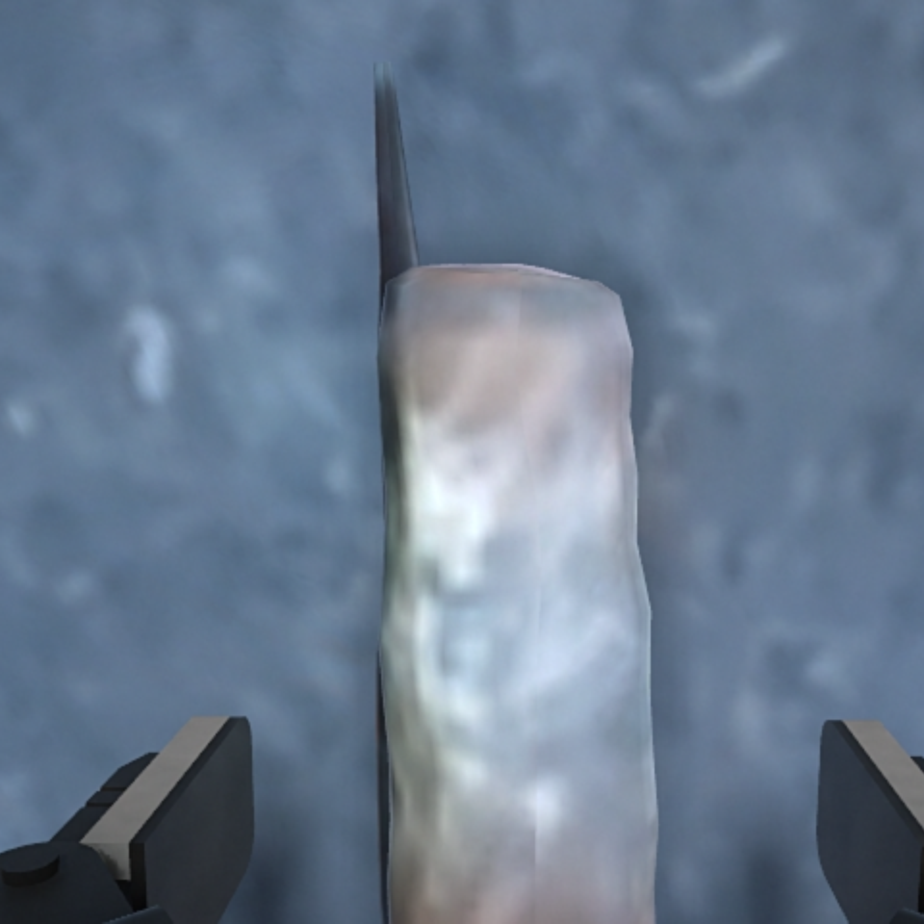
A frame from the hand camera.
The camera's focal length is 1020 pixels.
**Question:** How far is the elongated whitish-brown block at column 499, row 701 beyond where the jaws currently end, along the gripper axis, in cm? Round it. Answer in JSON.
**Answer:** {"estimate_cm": 2}

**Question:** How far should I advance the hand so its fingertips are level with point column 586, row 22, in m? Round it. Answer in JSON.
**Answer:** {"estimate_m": 0.04}

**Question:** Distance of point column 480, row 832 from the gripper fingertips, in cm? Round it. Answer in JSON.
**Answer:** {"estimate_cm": 3}

